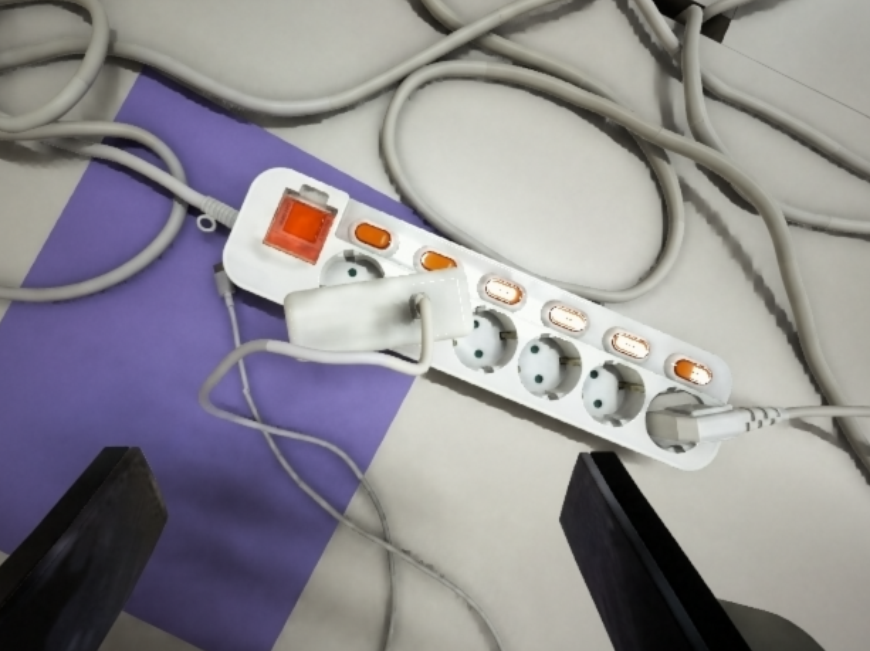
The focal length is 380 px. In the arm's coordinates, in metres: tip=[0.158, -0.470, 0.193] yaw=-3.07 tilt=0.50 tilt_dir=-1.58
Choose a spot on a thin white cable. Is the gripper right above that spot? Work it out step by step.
Thin white cable: pixel (215, 377)
Spot straight below the gripper: (373, 371)
Error right in the picture ≈ -0.051 m
Error up in the picture ≈ 0.011 m
Picture right, in the arm's axes = (cos(yaw), sin(yaw)) = (cos(-3.07), sin(-3.07)) = (-0.997, -0.072)
Picture up, in the arm's axes = (-sin(yaw), cos(yaw)) = (0.072, -0.997)
Move = error right × picture right + error up × picture up = -0.051 × (-0.997, -0.072) + 0.011 × (0.072, -0.997) = (0.052, -0.007) m
Target = tip + move = (0.158, -0.470) + (0.052, -0.007) = (0.210, -0.477) m
Distance to move = √(0.052² + (-0.007)²) = 0.052 m
Lined up (within 0.02 m)? 0.052 ≥ 0.02, so no
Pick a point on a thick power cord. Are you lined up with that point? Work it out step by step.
Thick power cord: pixel (714, 155)
Spot straight below the gripper: (373, 371)
Error right in the picture ≈ 0.216 m
Error up in the picture ≈ 0.139 m
Picture right, in the arm's axes = (cos(yaw), sin(yaw)) = (cos(-3.07), sin(-3.07)) = (-0.997, -0.072)
Picture up, in the arm's axes = (-sin(yaw), cos(yaw)) = (0.072, -0.997)
Move = error right × picture right + error up × picture up = 0.216 × (-0.997, -0.072) + 0.139 × (0.072, -0.997) = (-0.205, -0.154) m
Target = tip + move = (0.158, -0.470) + (-0.205, -0.154) = (-0.047, -0.624) m
Distance to move = √((-0.205)² + (-0.154)²) = 0.256 m
Lined up (within 0.02 m)? 0.256 ≥ 0.02, so no
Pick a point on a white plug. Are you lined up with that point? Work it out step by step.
White plug: pixel (700, 423)
Spot straight below the gripper: (373, 371)
Error right in the picture ≈ 0.179 m
Error up in the picture ≈ -0.024 m
Picture right, in the arm's axes = (cos(yaw), sin(yaw)) = (cos(-3.07), sin(-3.07)) = (-0.997, -0.072)
Picture up, in the arm's axes = (-sin(yaw), cos(yaw)) = (0.072, -0.997)
Move = error right × picture right + error up × picture up = 0.179 × (-0.997, -0.072) + (-0.024) × (0.072, -0.997) = (-0.180, 0.011) m
Target = tip + move = (0.158, -0.470) + (-0.180, 0.011) = (-0.022, -0.459) m
Distance to move = √((-0.180)² + 0.011²) = 0.180 m
Lined up (within 0.02 m)? 0.180 ≥ 0.02, so no
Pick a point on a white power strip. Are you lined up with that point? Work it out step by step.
White power strip: pixel (585, 383)
Spot straight below the gripper: (373, 371)
Error right in the picture ≈ 0.136 m
Error up in the picture ≈ -0.007 m
Picture right, in the arm's axes = (cos(yaw), sin(yaw)) = (cos(-3.07), sin(-3.07)) = (-0.997, -0.072)
Picture up, in the arm's axes = (-sin(yaw), cos(yaw)) = (0.072, -0.997)
Move = error right × picture right + error up × picture up = 0.136 × (-0.997, -0.072) + (-0.007) × (0.072, -0.997) = (-0.136, -0.003) m
Target = tip + move = (0.158, -0.470) + (-0.136, -0.003) = (0.022, -0.473) m
Distance to move = √((-0.136)² + (-0.003)²) = 0.136 m
Lined up (within 0.02 m)? 0.136 ≥ 0.02, so no
